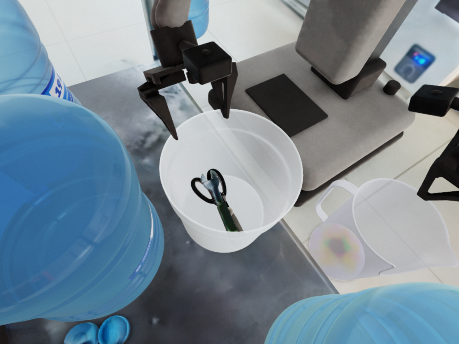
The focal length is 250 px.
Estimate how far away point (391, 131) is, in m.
0.711
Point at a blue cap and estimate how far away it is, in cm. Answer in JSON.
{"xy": [113, 324], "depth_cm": 49.8}
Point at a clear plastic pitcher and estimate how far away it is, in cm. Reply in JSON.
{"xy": [380, 217], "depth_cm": 62.6}
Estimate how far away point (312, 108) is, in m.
0.700
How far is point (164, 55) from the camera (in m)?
0.322
